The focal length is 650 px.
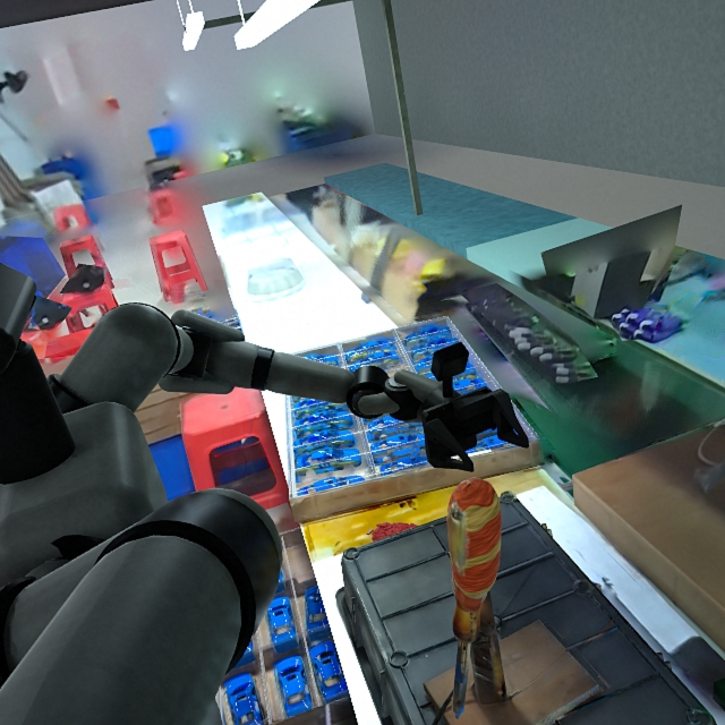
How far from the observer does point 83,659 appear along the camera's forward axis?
0.214 m

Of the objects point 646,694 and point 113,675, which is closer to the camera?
point 113,675

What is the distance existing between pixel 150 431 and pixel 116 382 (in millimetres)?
1896

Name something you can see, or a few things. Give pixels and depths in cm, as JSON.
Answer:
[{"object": "wrapped post", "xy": [512, 668], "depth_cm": 68.3}]

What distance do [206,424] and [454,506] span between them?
1728mm

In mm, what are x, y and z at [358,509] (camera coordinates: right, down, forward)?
(-7, 258, 1145)

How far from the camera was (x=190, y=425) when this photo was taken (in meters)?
2.160

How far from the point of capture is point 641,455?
103.3 centimetres

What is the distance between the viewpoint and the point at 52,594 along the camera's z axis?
37.1 centimetres

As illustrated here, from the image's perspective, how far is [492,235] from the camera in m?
2.559

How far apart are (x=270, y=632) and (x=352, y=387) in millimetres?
586

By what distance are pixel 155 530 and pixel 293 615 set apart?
1.032m

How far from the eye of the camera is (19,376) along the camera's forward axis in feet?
1.516

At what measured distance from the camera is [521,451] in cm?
115.2

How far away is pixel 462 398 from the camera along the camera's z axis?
85.1cm

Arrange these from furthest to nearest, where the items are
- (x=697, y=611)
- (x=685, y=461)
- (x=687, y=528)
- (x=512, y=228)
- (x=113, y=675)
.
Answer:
(x=512, y=228)
(x=685, y=461)
(x=687, y=528)
(x=697, y=611)
(x=113, y=675)

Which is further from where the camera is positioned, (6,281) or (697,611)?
(697,611)

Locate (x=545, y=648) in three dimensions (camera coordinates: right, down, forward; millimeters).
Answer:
(196, 306, 697)
